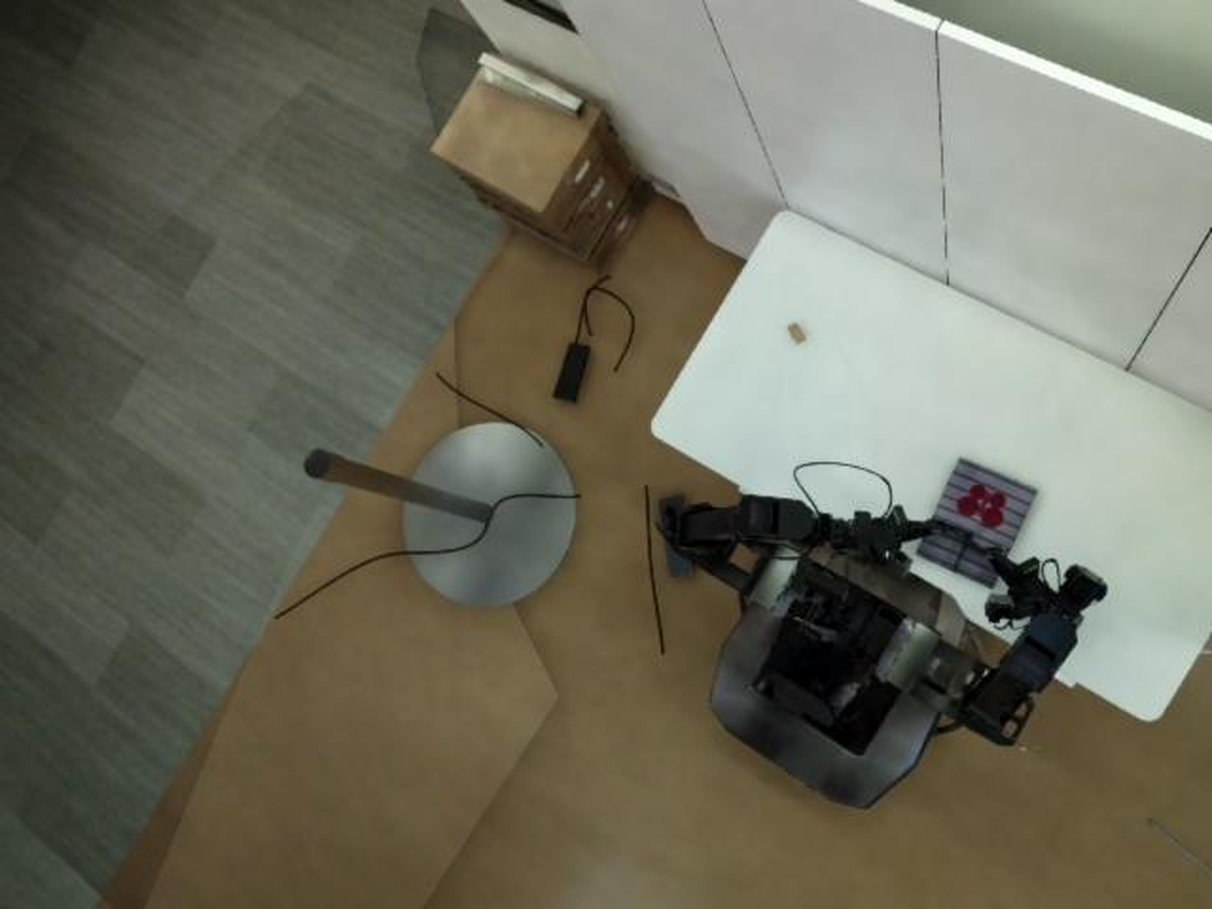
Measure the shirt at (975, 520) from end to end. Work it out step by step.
Actual span ≈ 22.6 cm
Edge pixels: (952, 571), (998, 471)
Apparent span = √((998 - 952)² + (571 - 471)²) = 110 px
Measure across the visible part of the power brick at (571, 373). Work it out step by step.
Actual span ≈ 17.3 cm
Edge pixels: (564, 399), (579, 344)
Apparent span = √((579 - 564)² + (399 - 344)²) = 57 px
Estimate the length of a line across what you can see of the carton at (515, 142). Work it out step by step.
Actual span ≈ 28.0 cm
Edge pixels: (490, 189), (542, 94)
Apparent span = √((542 - 490)² + (189 - 94)²) = 108 px
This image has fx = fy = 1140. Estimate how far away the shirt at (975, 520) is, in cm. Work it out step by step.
Depth = focal length × actual span / apparent span = 1140 × 22.6 / 110 = 234.2 cm
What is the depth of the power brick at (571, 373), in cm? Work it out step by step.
Depth = focal length × actual span / apparent span = 1140 × 17.3 / 57 = 346.0 cm
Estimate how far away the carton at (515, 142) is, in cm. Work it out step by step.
Depth = focal length × actual span / apparent span = 1140 × 28.0 / 108 = 295.6 cm
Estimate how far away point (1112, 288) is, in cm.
193.0
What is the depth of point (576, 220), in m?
3.158
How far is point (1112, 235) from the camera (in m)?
1.729
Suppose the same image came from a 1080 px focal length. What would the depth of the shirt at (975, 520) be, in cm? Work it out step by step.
Depth = focal length × actual span / apparent span = 1080 × 22.6 / 110 = 221.9 cm
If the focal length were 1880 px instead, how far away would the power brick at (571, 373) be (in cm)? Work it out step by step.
Depth = focal length × actual span / apparent span = 1880 × 17.3 / 57 = 570.6 cm
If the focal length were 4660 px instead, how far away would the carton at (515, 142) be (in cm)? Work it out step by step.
Depth = focal length × actual span / apparent span = 4660 × 28.0 / 108 = 1208.1 cm
